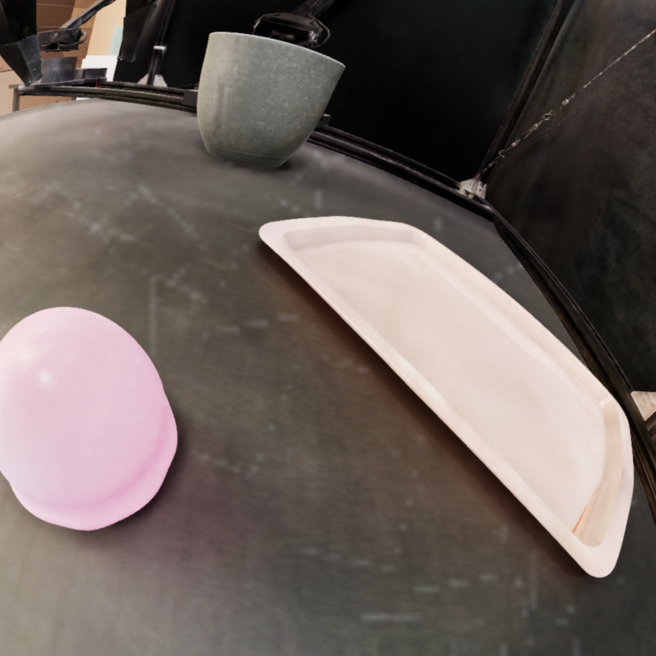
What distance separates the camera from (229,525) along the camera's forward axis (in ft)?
0.220

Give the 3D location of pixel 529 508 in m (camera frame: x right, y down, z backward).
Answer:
(0.062, 0.055, -0.083)

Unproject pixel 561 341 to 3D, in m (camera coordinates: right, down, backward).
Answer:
(0.185, 0.009, -0.227)

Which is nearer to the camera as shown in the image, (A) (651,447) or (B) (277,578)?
(B) (277,578)

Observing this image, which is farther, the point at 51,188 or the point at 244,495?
the point at 51,188

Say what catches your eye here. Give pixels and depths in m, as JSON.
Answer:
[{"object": "pale pink tray", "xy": [457, 358], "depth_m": 0.146}, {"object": "grey rounded container", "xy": [278, 105], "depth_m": 0.225}]

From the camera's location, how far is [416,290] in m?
0.181

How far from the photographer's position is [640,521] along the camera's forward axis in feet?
0.342

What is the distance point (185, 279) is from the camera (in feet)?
0.420

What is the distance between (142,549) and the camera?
55mm

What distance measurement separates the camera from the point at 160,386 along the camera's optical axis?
0.060 meters

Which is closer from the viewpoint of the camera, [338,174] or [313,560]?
[313,560]

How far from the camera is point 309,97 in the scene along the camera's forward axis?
0.232 m

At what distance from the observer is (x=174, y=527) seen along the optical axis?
6.2cm

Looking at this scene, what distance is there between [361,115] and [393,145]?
9.6cm

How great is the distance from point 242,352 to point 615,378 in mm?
245

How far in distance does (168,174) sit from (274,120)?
0.303ft

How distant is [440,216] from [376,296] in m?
0.259
